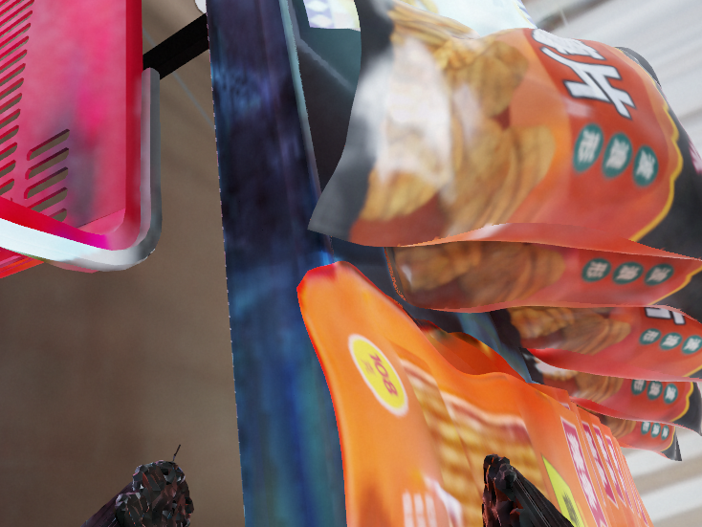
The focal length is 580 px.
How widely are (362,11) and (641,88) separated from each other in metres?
0.10

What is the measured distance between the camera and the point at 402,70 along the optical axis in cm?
17.0

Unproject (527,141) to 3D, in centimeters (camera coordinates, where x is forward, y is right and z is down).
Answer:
(17.5, 5.3, -3.7)

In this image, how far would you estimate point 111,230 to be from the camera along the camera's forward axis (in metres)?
0.26

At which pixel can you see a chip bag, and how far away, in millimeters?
(447, 92), 171 millimeters

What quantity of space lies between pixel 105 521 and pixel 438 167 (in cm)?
12.7

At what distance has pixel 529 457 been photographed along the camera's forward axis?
201 millimetres

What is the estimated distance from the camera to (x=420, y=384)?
0.545ft

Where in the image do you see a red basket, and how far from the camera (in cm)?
[119, 223], 26.6 cm

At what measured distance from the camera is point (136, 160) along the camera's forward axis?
0.29m

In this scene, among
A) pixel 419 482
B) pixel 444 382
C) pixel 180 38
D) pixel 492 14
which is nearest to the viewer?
pixel 419 482

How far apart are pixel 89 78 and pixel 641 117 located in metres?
0.28

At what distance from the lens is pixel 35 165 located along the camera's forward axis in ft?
1.04

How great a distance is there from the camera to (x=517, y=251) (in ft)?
0.75

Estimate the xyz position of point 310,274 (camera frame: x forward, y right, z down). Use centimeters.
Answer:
(13.8, -1.0, 0.3)

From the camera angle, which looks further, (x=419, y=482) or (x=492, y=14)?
(x=492, y=14)

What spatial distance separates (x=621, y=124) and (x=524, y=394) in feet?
0.35

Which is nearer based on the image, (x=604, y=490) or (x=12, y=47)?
(x=604, y=490)

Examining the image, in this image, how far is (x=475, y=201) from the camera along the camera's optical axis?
177mm
